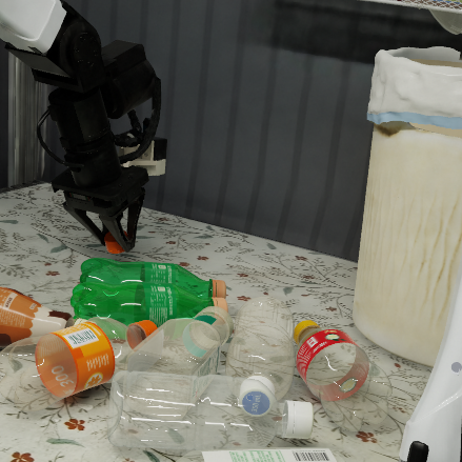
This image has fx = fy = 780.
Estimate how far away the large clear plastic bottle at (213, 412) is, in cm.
61.5
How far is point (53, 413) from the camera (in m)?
0.666
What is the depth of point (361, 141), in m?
1.121
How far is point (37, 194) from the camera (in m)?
1.267
